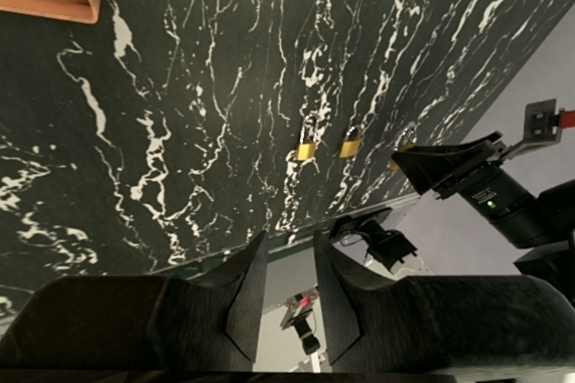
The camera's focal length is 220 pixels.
Q: How far does the TCP still need to travel forward to reach the level of the surface at [494, 205]?
[A] 0.065 m [B] 0.038 m [C] 0.111 m
A: C
Q: How far does the brass padlock at pixel [345, 150] sit from the gripper fingertips?
[A] 0.575 m [B] 0.283 m
A: B
Q: My fingers vs the surface at [484, 0]: how far apart, left to right?
[A] 0.271 m left [B] 0.271 m right
A: B
Q: What lateral offset separates the surface at [494, 205] from the gripper's fingertips?
[A] 0.270 m left [B] 0.270 m right
A: B
Q: In gripper-forward terms, how far away is the surface at [484, 0] from the tips?
[A] 0.190 m [B] 0.340 m
A: B
